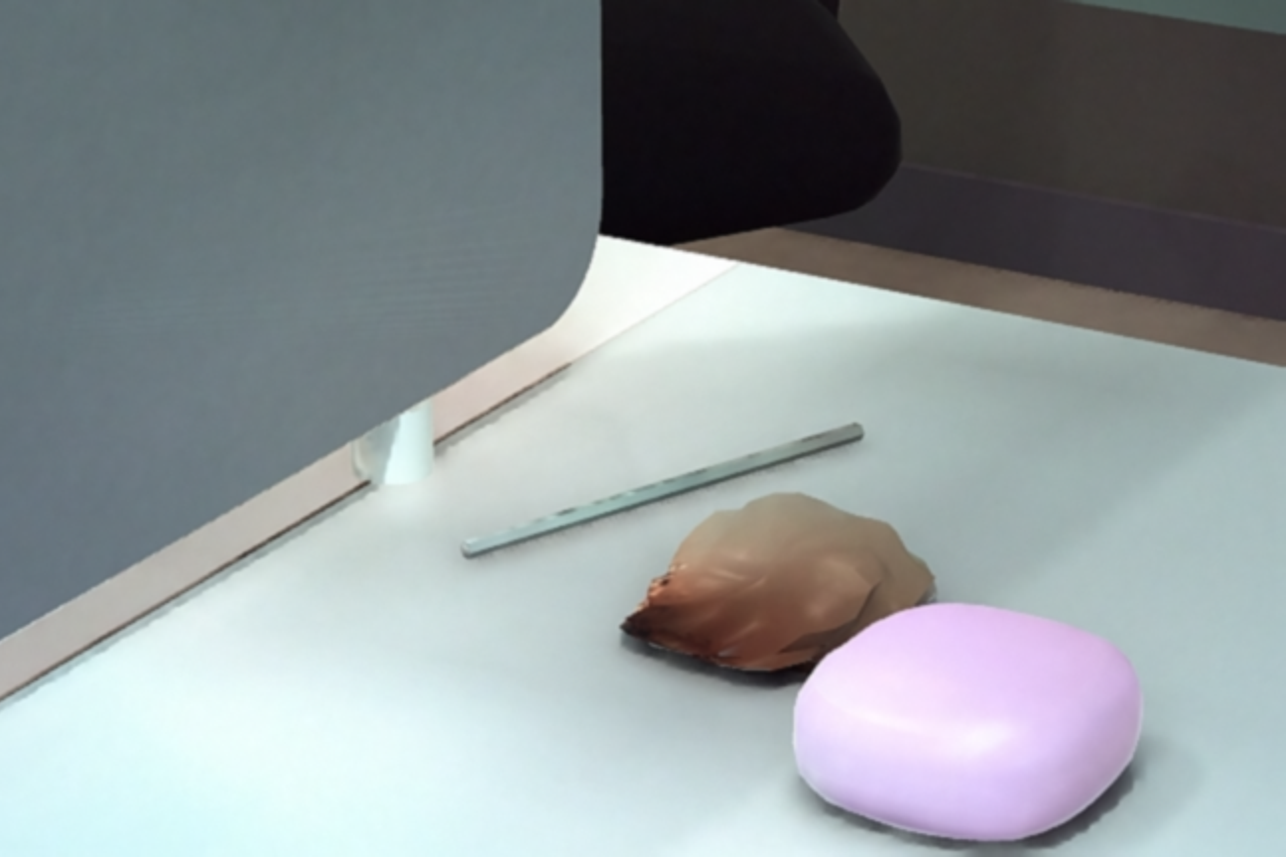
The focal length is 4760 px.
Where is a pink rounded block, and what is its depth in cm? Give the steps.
Location: (975, 750)
Opposite edges: (798, 693), (1134, 749)
Apparent size = sqrt((1134 - 798)^2 + (749 - 693)^2) = 341 px
Actual size: about 8.0 cm
Depth = focal length * actual size / apparent size = 4760 * 8.0 / 341 = 111.7 cm
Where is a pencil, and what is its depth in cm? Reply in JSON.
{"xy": [542, 530], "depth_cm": 127.7}
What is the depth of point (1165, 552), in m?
1.269
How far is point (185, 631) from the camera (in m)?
1.222
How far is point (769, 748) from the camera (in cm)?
115.5
